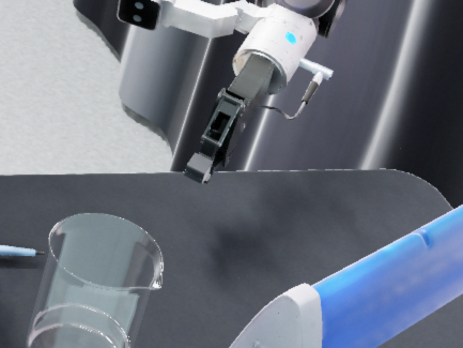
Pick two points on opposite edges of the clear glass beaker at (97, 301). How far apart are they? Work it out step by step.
Real size ≈ 8.6 cm
Edges: (39, 289), (144, 312)
Apparent size = √((144 - 39)² + (312 - 289)²) = 107 px
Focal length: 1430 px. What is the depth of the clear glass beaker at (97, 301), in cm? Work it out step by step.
Distance from the camera = focal length · real size / apparent size = 1430 · 8.6 / 107 = 114.9 cm
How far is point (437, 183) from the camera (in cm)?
193.2
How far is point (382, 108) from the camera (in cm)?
210.2
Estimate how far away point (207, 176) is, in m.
1.328
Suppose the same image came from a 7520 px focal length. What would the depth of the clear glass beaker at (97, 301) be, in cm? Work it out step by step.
Distance from the camera = focal length · real size / apparent size = 7520 · 8.6 / 107 = 604.4 cm
